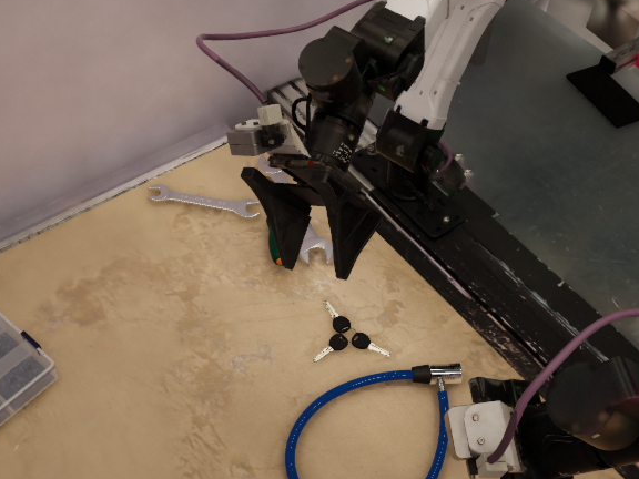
**please estimate depth for the spot at x=23, y=13
Measure in centimeters. Number only.**
98.1

**please estimate depth for the flat black slab seen at x=610, y=94
Measure in centimeters. Number only.**
134.2

**please estimate depth for the black headed keys seen at x=365, y=344
Measure in centimeters. Number only.**
103.8

**please estimate depth for the blue cable seen at x=429, y=376
Measure in centimeters. Number only.**
99.3

**please estimate depth for the spot at x=377, y=212
Measure in centimeters. Number only.**
84.8

**please estimate depth for the spot at x=338, y=202
Measure in centimeters. Number only.**
81.3

**Report the depth value at the spot at x=341, y=235. Measure in centimeters. Number only.**
84.2

